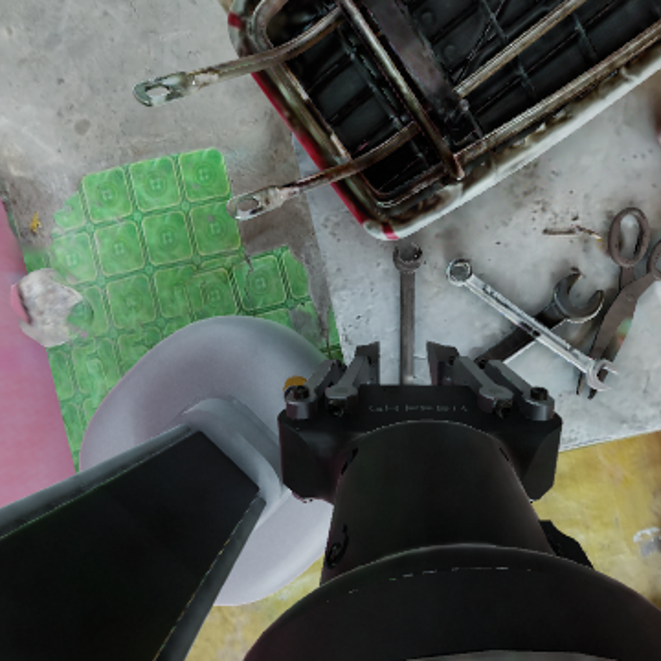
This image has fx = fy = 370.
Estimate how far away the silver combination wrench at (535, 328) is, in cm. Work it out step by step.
True span ≈ 13.0 cm
Opposite edges: (446, 266), (598, 372)
Apparent span = √((598 - 446)² + (372 - 266)²) = 185 px
Depth = focal length × true span / apparent span = 370 × 13.0 / 185 = 26.0 cm
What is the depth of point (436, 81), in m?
0.200
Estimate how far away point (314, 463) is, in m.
0.108
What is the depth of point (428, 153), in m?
0.229
